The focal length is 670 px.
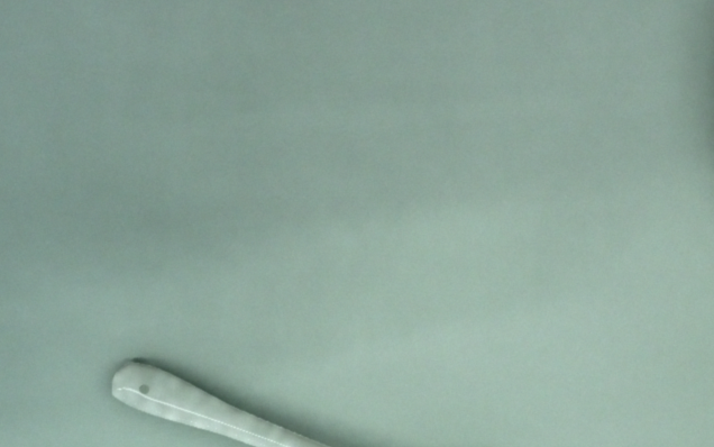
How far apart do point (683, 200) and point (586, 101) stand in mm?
55

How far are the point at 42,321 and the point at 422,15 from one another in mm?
120

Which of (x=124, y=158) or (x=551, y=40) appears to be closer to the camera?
(x=124, y=158)

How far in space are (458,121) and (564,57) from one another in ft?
0.14

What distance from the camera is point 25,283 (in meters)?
0.14

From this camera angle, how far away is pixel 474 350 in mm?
192

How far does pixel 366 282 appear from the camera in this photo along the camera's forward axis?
177 millimetres

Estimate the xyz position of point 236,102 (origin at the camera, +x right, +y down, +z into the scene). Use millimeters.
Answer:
(-28, -28, 161)

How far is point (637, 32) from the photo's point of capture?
21.5 cm

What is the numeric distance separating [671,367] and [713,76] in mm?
103

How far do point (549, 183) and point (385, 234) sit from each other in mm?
58

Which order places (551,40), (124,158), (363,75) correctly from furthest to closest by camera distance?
(551,40), (363,75), (124,158)

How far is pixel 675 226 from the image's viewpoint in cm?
22.6

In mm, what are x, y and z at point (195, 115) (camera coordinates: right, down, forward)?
(-37, -25, 157)

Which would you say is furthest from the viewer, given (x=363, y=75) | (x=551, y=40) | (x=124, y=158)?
(x=551, y=40)

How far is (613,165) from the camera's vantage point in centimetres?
21.3

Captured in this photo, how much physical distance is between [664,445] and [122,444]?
0.597ft

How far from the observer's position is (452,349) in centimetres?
18.9

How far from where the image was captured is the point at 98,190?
149 millimetres

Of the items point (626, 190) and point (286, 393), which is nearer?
point (286, 393)

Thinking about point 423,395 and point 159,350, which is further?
point 423,395

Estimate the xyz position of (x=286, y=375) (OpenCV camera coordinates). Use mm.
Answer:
(-18, 39, 168)

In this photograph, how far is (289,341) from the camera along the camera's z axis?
0.17 m
